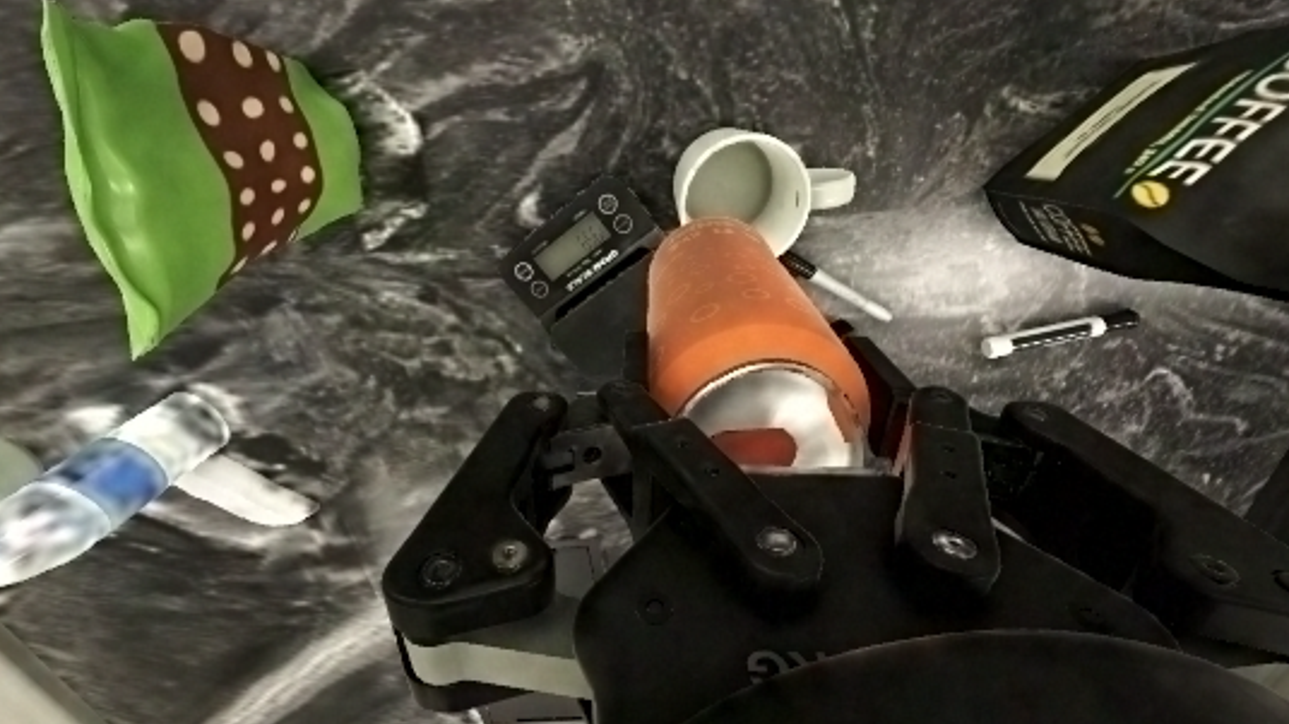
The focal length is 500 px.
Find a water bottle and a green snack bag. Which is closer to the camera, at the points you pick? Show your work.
Water bottle: at (97, 487), depth ~ 40.2 cm
Green snack bag: at (162, 140), depth ~ 23.9 cm
Comparison: 23.9 < 40.2
Closer: green snack bag
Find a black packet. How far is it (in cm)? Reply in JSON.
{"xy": [1169, 145], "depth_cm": 27.5}
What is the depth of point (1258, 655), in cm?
7.1
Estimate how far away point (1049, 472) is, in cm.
11.7
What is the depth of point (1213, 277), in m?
0.263
